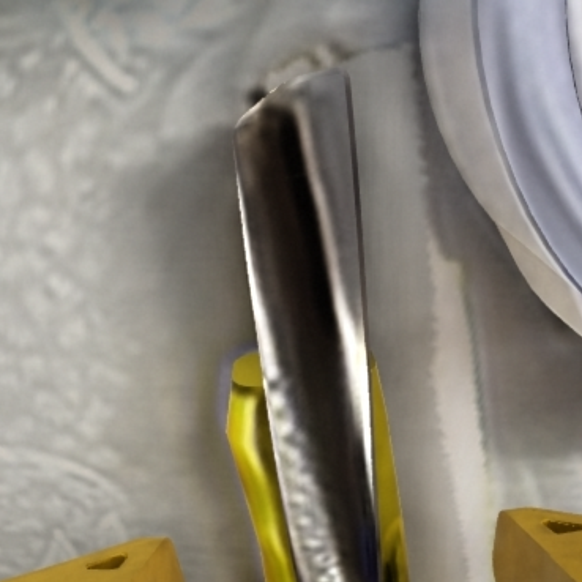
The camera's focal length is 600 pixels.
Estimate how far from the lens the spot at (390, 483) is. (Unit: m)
0.087 m or so.
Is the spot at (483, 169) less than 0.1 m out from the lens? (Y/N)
Y
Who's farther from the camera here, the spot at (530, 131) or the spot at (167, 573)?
The spot at (167, 573) is farther.
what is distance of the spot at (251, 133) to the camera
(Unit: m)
Maybe 0.069 m.
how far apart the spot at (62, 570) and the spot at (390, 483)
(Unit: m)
0.051 m
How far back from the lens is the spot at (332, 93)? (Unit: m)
That's 0.068 m.
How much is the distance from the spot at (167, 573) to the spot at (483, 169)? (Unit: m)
0.075 m
